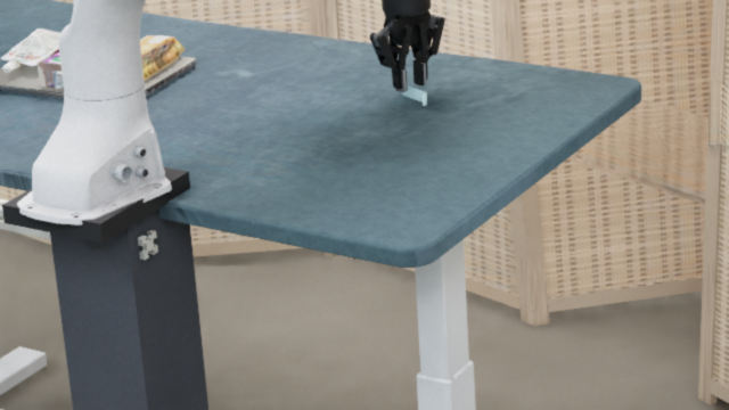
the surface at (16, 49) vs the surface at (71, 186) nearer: surface at (71, 186)
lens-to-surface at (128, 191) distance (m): 2.78
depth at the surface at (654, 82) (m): 3.95
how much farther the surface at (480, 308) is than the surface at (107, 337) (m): 1.29
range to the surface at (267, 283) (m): 4.34
